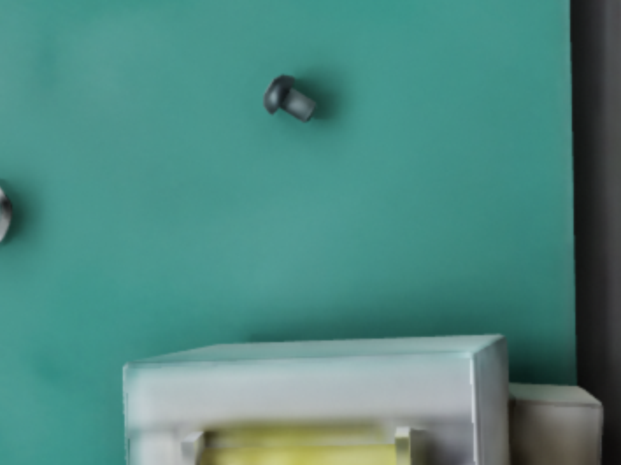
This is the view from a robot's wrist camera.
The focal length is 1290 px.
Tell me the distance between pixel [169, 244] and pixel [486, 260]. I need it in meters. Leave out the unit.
0.04
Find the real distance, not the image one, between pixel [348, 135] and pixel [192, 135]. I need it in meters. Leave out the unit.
0.02
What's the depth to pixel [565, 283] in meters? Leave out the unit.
0.15
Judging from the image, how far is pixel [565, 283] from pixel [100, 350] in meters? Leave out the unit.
0.06
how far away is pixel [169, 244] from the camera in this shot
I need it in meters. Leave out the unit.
0.15
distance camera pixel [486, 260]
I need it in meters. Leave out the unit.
0.15
